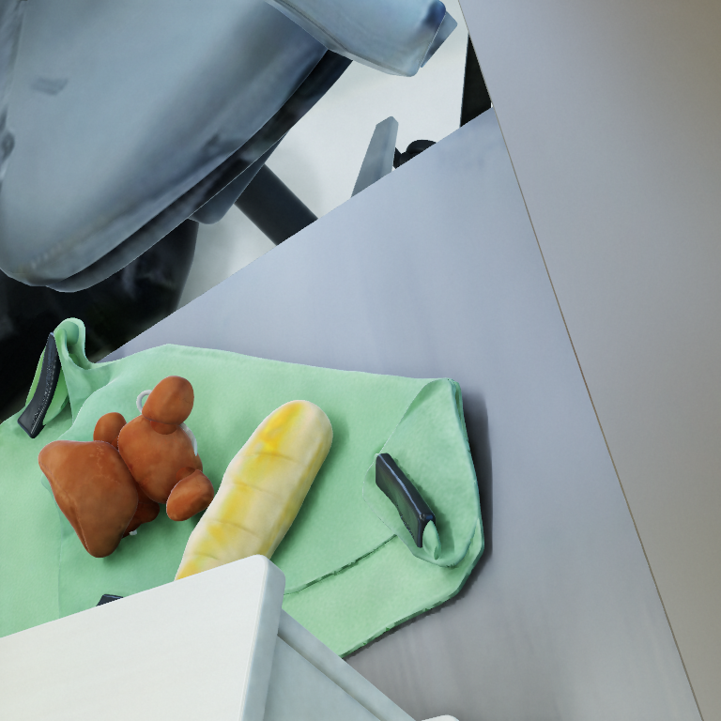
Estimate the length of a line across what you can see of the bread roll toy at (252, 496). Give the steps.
Physical size ≈ 3.2 cm
Edges: (222, 480), (293, 519)
Apparent size = sqrt((293 - 222)^2 + (519 - 480)^2) = 81 px
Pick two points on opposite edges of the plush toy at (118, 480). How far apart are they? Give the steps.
Physical size ≈ 6.3 cm
Edges: (62, 512), (195, 438)
Apparent size = sqrt((195 - 62)^2 + (512 - 438)^2) = 152 px
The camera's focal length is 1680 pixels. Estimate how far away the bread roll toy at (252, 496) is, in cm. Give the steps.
Depth = focal length * physical size / apparent size = 1680 * 3.2 / 81 = 66.4 cm
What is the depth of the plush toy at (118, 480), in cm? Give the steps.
Depth = focal length * physical size / apparent size = 1680 * 6.3 / 152 = 69.6 cm
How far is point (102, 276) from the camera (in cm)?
142.7
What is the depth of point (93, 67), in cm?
151.0
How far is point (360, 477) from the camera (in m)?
0.656
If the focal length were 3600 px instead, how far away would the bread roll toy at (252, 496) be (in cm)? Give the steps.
Depth = focal length * physical size / apparent size = 3600 * 3.2 / 81 = 142.2 cm
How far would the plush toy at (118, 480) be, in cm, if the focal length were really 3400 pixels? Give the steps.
Depth = focal length * physical size / apparent size = 3400 * 6.3 / 152 = 140.9 cm
